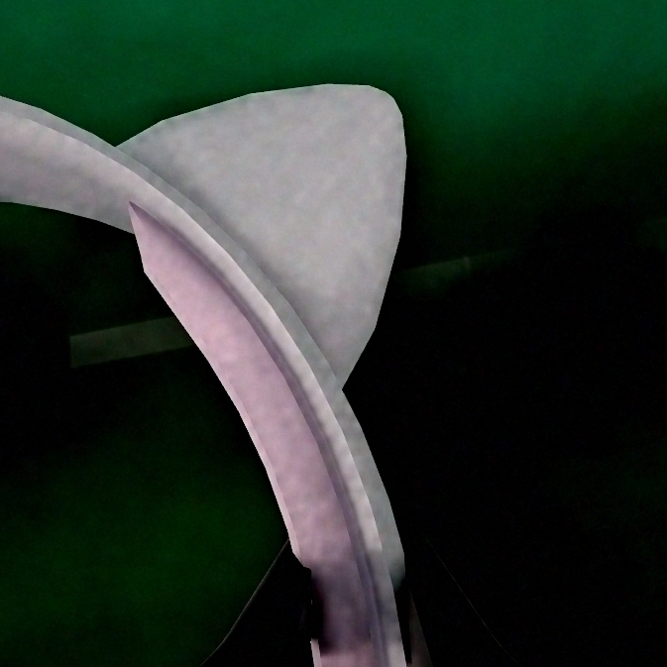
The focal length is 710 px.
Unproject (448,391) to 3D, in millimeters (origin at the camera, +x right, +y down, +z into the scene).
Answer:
(21, 11, 131)

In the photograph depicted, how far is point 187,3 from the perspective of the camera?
0.552 feet

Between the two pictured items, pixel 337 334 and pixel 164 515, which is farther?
pixel 164 515

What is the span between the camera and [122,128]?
6.46 inches

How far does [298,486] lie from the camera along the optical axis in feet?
0.30

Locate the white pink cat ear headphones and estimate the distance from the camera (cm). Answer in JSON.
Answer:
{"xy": [264, 299], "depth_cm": 9.8}

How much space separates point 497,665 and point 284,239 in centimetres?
6.3

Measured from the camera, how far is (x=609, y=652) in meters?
0.12

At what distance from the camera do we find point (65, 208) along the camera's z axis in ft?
0.43

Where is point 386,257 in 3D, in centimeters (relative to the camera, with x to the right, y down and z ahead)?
(0.8, -1.2, 11.3)

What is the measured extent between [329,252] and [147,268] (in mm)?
27

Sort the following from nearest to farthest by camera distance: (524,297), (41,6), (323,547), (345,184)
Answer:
(323,547)
(345,184)
(524,297)
(41,6)

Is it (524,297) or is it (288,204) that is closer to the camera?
(288,204)

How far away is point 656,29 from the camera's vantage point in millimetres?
139

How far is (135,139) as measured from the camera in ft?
0.38

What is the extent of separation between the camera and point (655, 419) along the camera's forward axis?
0.399ft

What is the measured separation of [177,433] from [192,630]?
0.04m

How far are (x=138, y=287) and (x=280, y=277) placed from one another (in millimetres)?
59
